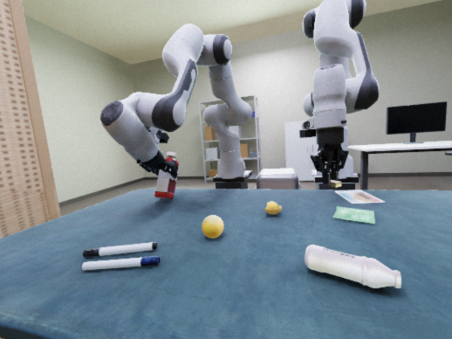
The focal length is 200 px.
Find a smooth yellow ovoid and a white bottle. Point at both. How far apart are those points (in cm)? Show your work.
Smooth yellow ovoid: at (214, 226), depth ≈ 44.0 cm
White bottle: at (359, 265), depth ≈ 28.1 cm
Gap across the image ≈ 21.1 cm
Depth gap = 44.0 - 28.1 = 15.9 cm
Total distance = sqrt(gap across the image^2 + depth gap^2) = sqrt(21.1^2 + 15.9^2) = 26.4 cm
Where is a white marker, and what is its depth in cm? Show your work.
Position in the image: (122, 261)
Edge pixels: (81, 266), (140, 261)
Apparent size = sqrt((140 - 81)^2 + (266 - 261)^2) = 59 px
True size ≈ 10.6 cm
Depth = focal length * true size / apparent size = 200 * 10.6 / 59 = 35.9 cm
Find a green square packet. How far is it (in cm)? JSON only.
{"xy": [369, 218], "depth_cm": 49.0}
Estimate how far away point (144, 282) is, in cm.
32.4
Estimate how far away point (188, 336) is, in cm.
22.9
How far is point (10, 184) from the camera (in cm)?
60.6
